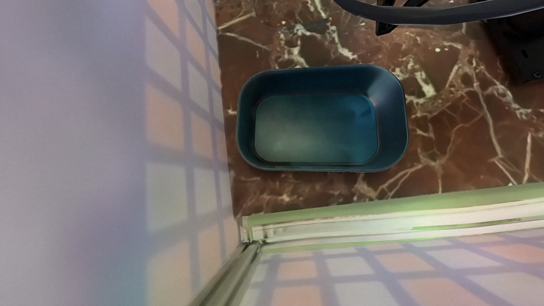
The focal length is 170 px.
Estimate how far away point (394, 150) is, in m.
0.253
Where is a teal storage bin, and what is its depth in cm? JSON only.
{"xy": [301, 103], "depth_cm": 31.9}
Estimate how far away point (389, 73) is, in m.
0.255
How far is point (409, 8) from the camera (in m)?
0.075
